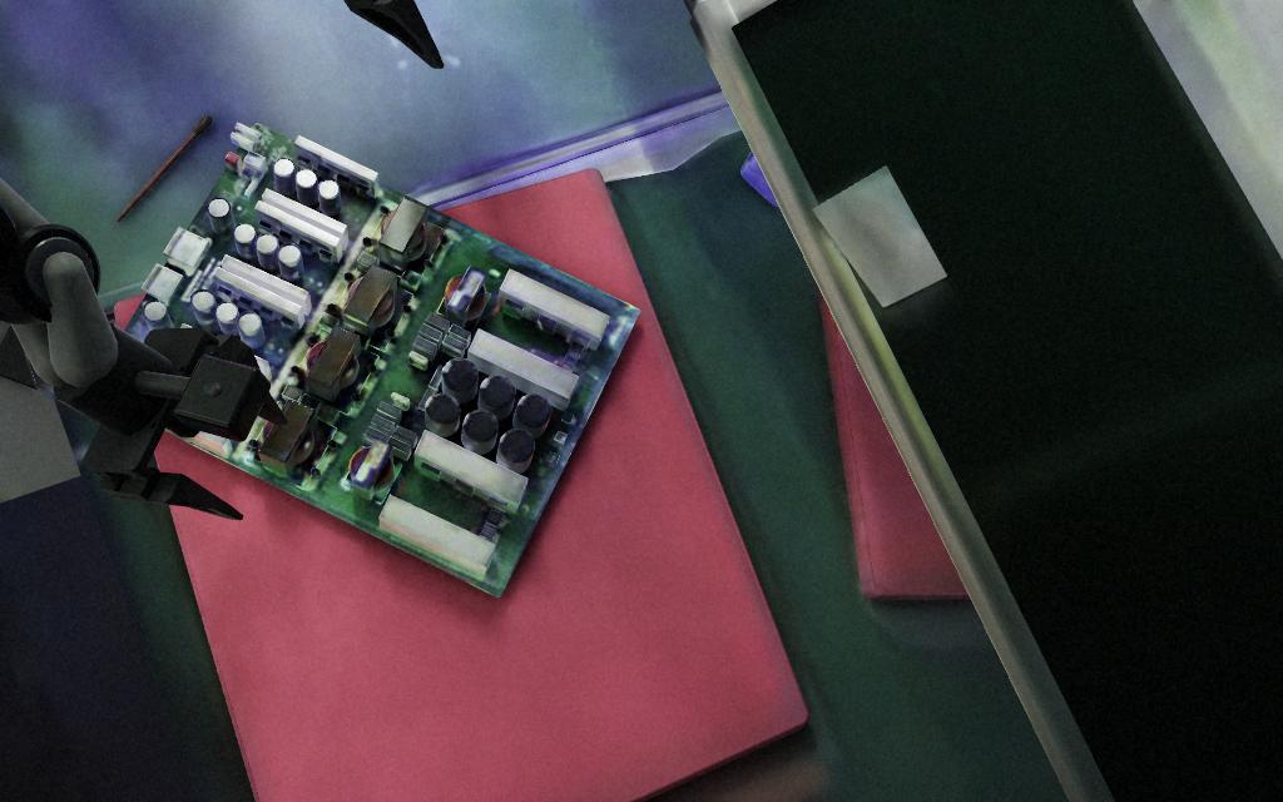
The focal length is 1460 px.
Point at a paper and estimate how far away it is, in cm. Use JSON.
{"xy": [898, 271], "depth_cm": 93.6}
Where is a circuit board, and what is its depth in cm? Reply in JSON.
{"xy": [425, 412], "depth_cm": 110.2}
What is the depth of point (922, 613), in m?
1.17
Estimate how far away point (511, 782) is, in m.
1.06
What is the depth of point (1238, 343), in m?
0.96
